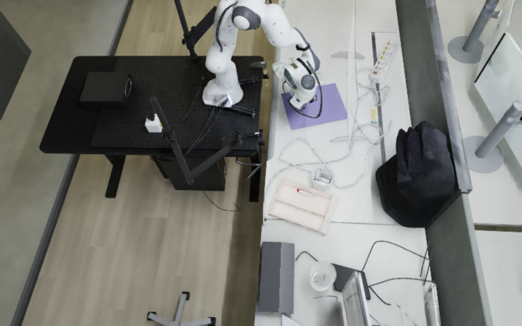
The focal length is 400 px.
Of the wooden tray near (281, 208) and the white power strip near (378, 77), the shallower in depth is the wooden tray.
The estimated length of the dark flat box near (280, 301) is 1.0ft.
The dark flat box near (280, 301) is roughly 0.5ft across.
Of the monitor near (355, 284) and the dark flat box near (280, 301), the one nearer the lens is the monitor.
